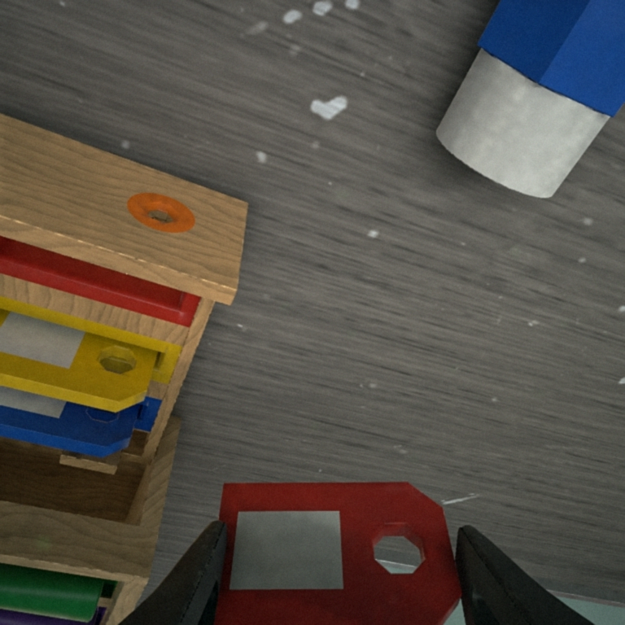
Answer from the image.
lateral correction for the blue white cylinder @ x=488, y=106: right
the blue white cylinder @ x=488, y=106 vertical alignment error from the gripper's centerline, hand camera: up 9.9 cm
TCP to the blue white cylinder @ x=488, y=106 along tool axis: 4.8 cm
